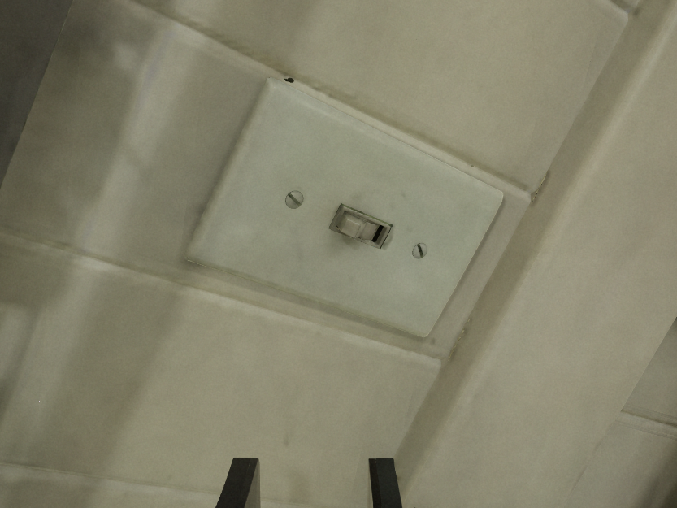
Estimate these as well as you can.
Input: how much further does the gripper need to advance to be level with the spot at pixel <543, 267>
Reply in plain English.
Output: In the pointing direction, the distance still to close between the jaws and the spot at pixel <543, 267> is 10.7 centimeters.
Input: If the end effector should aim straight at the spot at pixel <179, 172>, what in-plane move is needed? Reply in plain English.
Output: To center the spot at pixel <179, 172> on the tool axis, the gripper moves 4.7 centimeters to the left and 8.5 centimeters up.
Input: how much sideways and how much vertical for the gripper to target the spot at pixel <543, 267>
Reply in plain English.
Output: Depth aside, aligning with the spot at pixel <543, 267> needs a move of 9.2 centimeters to the right and 4.4 centimeters up.
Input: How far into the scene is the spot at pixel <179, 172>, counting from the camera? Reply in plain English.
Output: The picture puts the spot at pixel <179, 172> at a depth of 23.9 centimeters.
